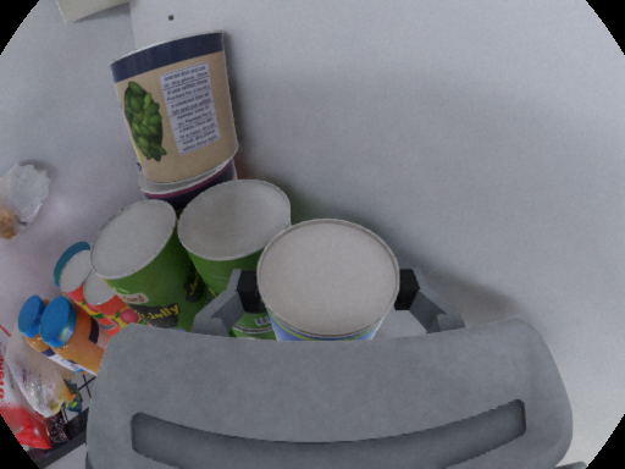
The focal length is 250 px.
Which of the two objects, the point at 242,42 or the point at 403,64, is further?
the point at 242,42

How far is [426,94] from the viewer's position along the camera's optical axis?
8.7 cm

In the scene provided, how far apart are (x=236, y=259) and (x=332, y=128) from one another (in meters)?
0.097

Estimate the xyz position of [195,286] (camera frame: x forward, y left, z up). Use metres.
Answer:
(0.197, 0.102, -0.045)

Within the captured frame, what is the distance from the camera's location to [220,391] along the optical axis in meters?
0.068

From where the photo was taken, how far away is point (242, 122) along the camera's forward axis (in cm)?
20.3

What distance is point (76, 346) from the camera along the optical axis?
24.1cm

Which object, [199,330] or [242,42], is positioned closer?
[199,330]

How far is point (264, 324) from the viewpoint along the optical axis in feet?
0.713

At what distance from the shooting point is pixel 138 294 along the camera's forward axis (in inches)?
5.84

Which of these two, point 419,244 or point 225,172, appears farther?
point 225,172

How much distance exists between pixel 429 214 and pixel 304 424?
112mm

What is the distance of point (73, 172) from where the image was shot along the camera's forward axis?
38.0 centimetres

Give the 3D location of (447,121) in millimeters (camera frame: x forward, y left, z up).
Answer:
(88, -58, 48)

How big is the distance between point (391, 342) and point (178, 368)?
0.080 meters

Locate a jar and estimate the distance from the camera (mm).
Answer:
(64, 312), 243 mm

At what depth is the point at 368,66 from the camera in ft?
0.322

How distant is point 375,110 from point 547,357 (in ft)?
0.467
